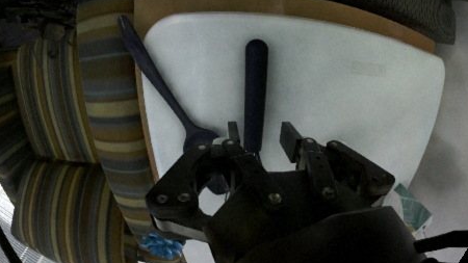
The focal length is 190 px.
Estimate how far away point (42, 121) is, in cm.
45.2
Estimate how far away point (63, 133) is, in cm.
47.0
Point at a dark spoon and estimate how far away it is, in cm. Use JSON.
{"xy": [126, 25], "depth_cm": 17.8}
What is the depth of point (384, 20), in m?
0.221
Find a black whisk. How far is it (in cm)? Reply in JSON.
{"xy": [255, 50], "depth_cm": 17.6}
